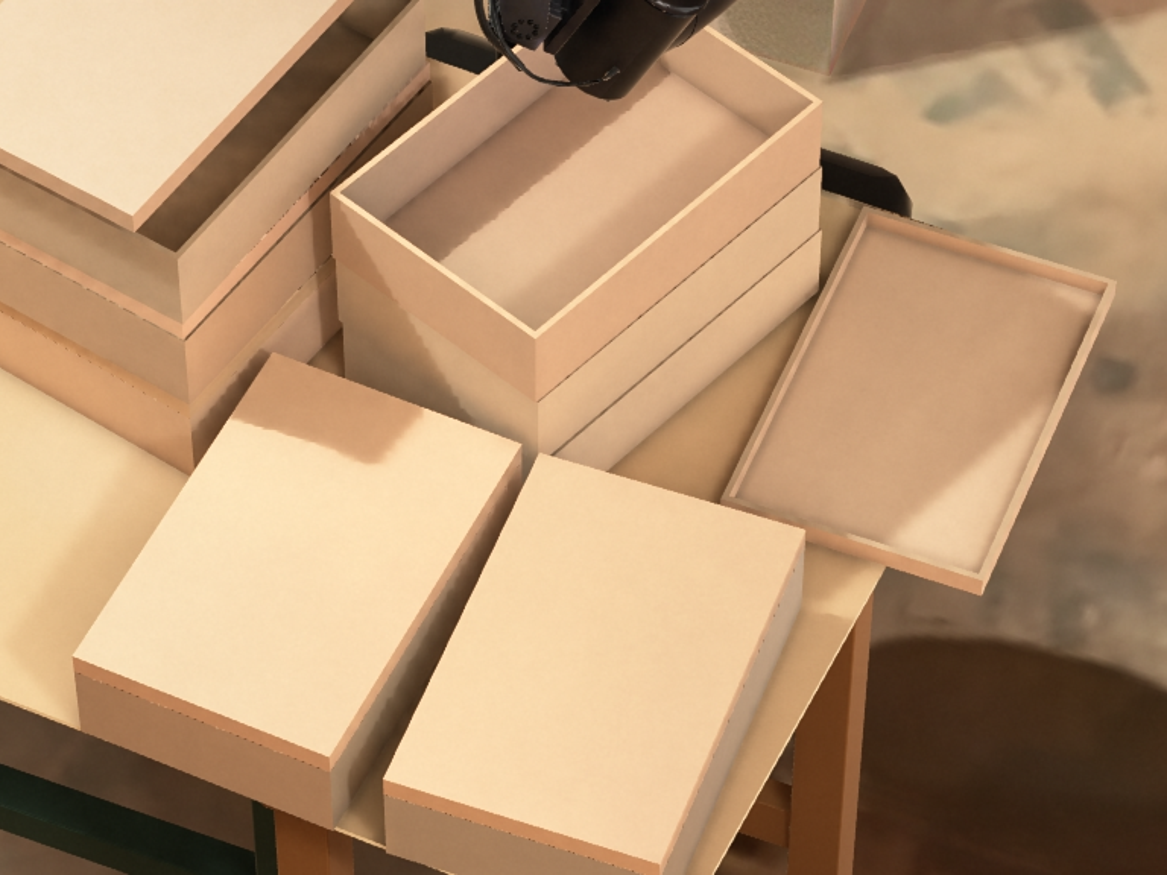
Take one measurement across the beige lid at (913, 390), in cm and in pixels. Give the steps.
Actual size ~ 24.0 cm
Opposite edges: (798, 340), (1045, 449)
Size in the image = sqrt((1045 - 798)**2 + (449 - 340)**2) = 270 px
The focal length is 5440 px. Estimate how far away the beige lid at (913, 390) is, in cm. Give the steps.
Distance from the camera = focal length * actual size / size in the image = 5440 * 24.0 / 270 = 483.6 cm
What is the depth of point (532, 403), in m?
4.471
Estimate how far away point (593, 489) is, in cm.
448.3
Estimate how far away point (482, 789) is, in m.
4.296
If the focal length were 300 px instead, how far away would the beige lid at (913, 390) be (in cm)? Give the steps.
Distance from the camera = focal length * actual size / size in the image = 300 * 24.0 / 270 = 26.7 cm
